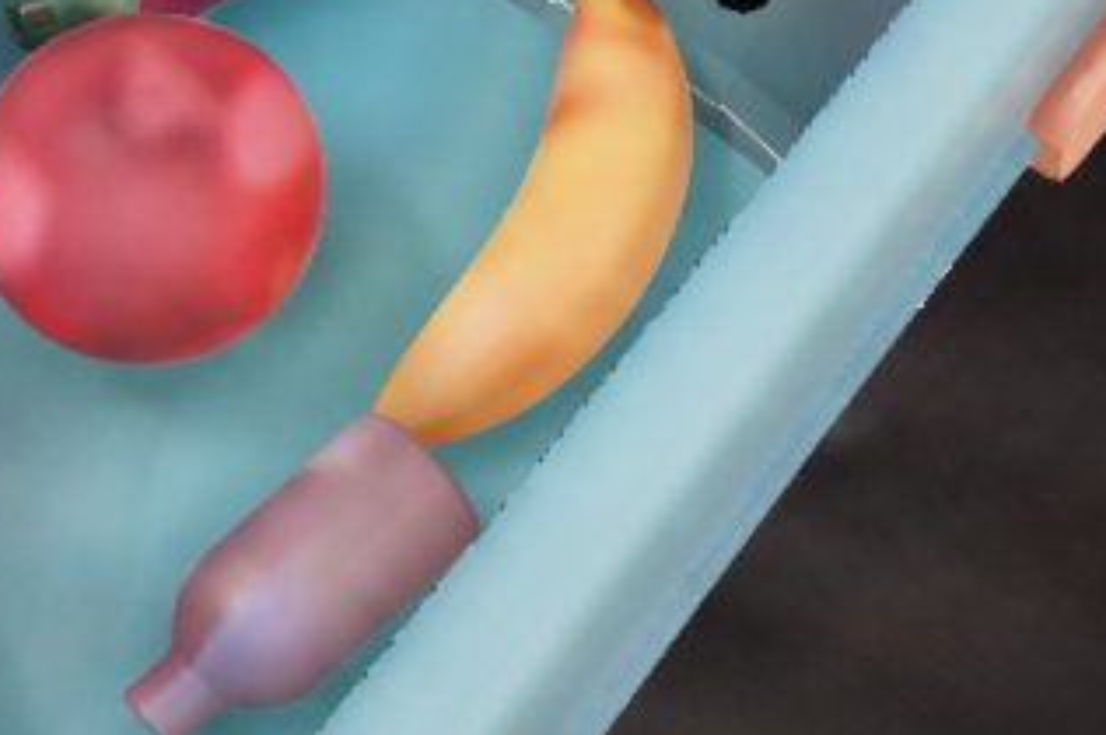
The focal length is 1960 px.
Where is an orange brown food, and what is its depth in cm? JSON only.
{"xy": [558, 285], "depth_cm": 24.5}
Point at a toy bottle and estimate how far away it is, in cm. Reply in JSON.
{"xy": [260, 621], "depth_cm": 22.4}
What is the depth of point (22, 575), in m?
0.25
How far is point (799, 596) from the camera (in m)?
0.25
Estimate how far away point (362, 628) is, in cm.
23.1
